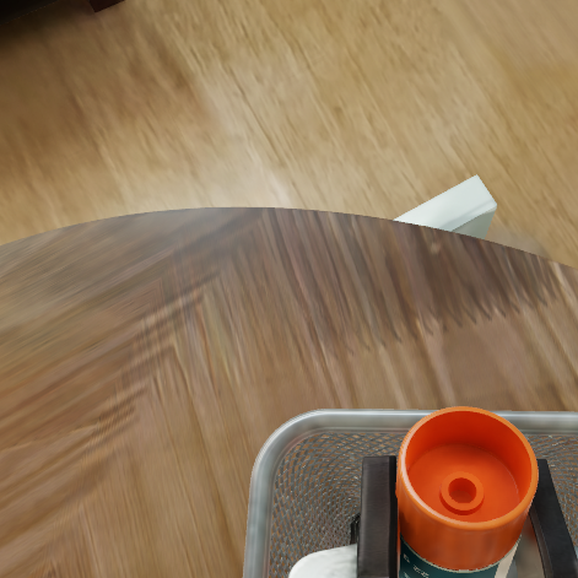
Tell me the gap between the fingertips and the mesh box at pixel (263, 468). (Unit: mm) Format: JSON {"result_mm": 52}
